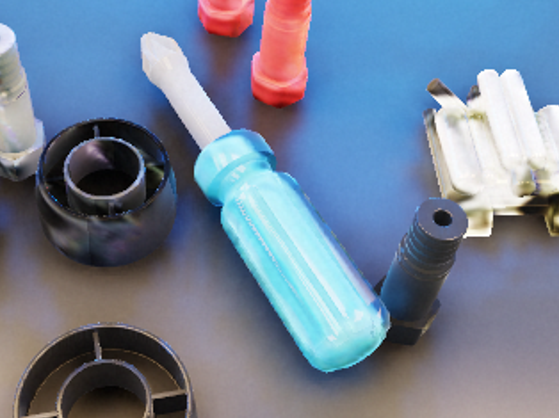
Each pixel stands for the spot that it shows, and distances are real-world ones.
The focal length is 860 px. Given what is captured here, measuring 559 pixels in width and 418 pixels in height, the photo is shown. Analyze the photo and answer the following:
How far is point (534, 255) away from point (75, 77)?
0.553 ft

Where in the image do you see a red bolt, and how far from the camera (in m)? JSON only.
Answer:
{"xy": [280, 52], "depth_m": 0.286}

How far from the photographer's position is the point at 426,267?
22.5 centimetres

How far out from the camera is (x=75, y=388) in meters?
0.22

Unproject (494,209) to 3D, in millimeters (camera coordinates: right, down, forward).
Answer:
(70, 0, 283)

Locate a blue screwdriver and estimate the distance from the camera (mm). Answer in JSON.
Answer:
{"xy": [328, 301], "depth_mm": 232}

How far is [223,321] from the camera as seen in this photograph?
0.832 ft

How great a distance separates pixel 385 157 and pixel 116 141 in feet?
0.31

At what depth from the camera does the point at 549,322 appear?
0.870 ft

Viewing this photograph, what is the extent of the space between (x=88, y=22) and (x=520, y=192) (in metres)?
0.17

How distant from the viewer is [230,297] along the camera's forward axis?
0.26 m

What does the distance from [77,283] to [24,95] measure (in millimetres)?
58

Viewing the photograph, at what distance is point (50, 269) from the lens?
258 mm

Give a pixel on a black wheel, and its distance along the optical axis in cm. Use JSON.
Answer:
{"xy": [148, 367], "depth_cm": 23.2}

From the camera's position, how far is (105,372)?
0.729 feet

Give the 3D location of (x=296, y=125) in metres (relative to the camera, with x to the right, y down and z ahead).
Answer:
(0.006, -0.029, 0.301)

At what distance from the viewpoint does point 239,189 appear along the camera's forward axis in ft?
0.83
